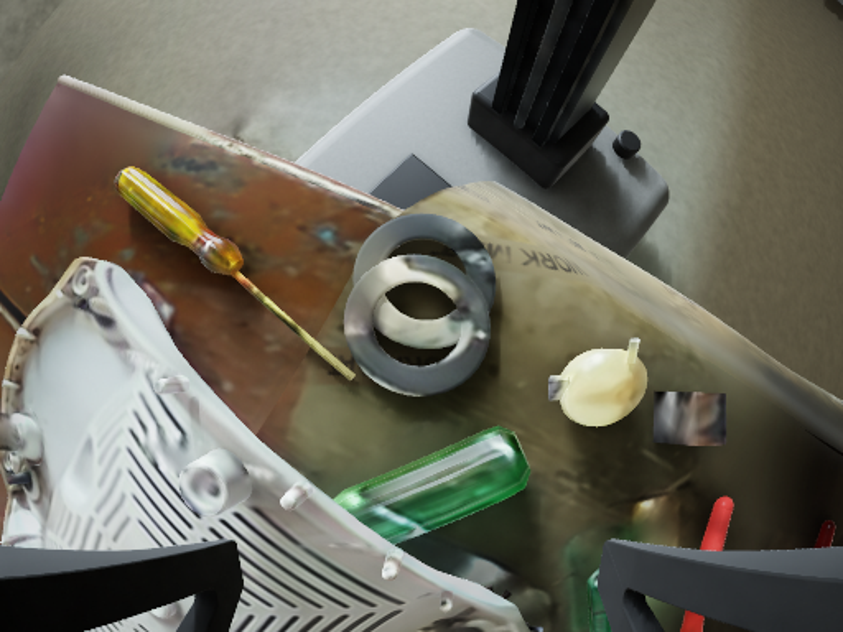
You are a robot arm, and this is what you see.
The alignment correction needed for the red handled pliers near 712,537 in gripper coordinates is 16 cm right and 6 cm down.
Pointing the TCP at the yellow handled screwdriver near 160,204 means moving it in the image up.
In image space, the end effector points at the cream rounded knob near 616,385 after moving up.
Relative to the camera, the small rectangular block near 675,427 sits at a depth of 17 cm.
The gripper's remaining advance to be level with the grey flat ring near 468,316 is 10 cm.
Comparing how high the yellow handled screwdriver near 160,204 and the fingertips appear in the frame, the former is higher.
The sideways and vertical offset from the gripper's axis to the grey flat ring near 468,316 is 2 cm right and 6 cm up.
